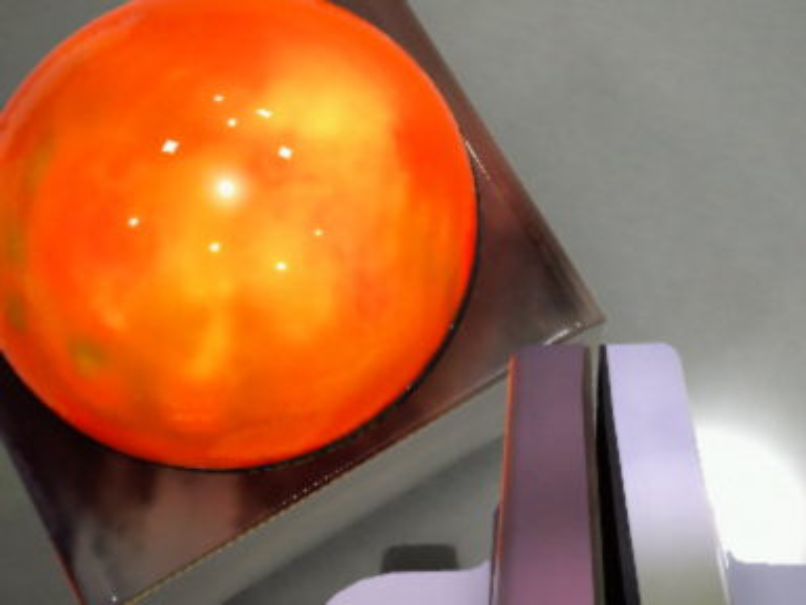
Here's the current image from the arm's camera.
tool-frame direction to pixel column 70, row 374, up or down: down
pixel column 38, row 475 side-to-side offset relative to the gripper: left: 94 millimeters
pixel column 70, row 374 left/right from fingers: left: 79 millimeters
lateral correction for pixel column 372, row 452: left: 34 millimeters
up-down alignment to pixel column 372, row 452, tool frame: down: 62 millimeters
